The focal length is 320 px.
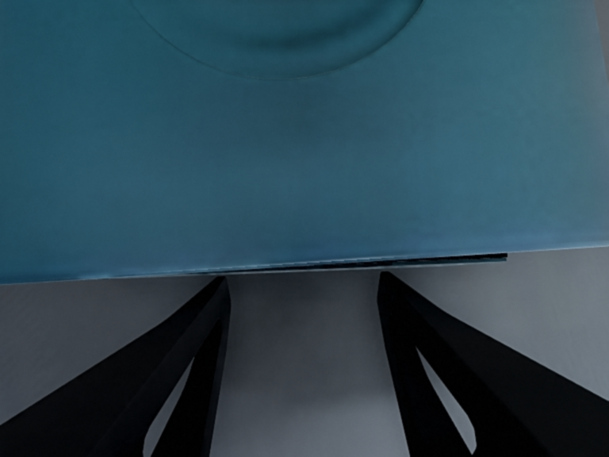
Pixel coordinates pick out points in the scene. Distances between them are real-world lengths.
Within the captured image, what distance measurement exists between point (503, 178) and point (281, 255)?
0.05m

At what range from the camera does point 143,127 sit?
71mm

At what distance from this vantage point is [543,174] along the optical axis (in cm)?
7.1

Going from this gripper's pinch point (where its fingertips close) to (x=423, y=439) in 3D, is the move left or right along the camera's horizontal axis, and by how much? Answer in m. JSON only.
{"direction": "right", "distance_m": 0.032}

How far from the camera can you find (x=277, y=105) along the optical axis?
72 mm

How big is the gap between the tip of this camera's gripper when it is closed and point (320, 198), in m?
0.05

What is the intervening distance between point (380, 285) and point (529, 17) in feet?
0.27

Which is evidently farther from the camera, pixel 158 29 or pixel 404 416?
pixel 404 416

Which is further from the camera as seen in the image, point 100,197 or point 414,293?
point 414,293

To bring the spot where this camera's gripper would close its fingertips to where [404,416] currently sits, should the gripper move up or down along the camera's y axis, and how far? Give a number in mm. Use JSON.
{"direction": "down", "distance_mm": 34}

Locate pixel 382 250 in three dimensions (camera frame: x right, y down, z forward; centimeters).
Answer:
(1.7, 0.5, 6.9)

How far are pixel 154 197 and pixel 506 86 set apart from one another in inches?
3.25

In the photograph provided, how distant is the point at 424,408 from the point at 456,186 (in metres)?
0.06

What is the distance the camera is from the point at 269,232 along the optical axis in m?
0.07

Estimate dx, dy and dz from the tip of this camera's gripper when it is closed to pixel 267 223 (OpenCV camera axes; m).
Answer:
(-0.008, -0.022, -0.047)

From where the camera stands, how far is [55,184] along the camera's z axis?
0.228 ft

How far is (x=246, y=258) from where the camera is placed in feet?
0.22

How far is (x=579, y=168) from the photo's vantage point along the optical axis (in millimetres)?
72

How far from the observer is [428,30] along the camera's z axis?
75 mm

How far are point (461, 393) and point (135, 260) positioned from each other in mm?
70

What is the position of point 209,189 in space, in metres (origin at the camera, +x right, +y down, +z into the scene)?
(-0.020, -0.008, 0.070)

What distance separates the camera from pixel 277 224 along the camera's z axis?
0.07m

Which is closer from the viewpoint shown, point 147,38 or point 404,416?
point 147,38

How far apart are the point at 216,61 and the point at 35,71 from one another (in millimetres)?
40

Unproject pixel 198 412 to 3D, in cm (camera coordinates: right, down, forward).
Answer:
(-3.0, 5.1, 9.0)
